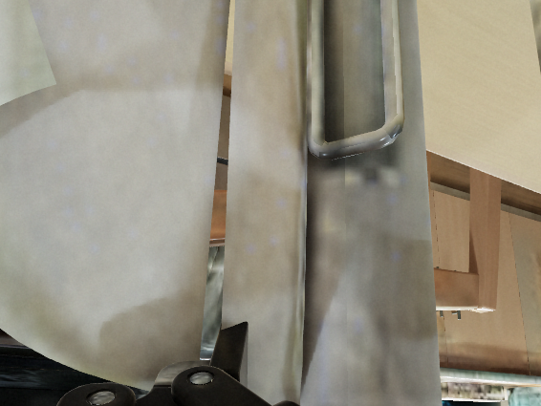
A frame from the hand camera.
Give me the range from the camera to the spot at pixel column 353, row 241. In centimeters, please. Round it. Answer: About 15 cm from the camera.
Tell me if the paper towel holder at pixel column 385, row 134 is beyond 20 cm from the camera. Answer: nope
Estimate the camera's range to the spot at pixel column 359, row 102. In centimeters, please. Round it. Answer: The spot at pixel column 359, row 102 sits about 17 cm away.
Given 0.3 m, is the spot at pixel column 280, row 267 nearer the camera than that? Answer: yep
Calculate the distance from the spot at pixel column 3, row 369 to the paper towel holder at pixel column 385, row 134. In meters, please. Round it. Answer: 1.34 m
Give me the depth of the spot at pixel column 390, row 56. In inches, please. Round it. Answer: 6 in, roughly.
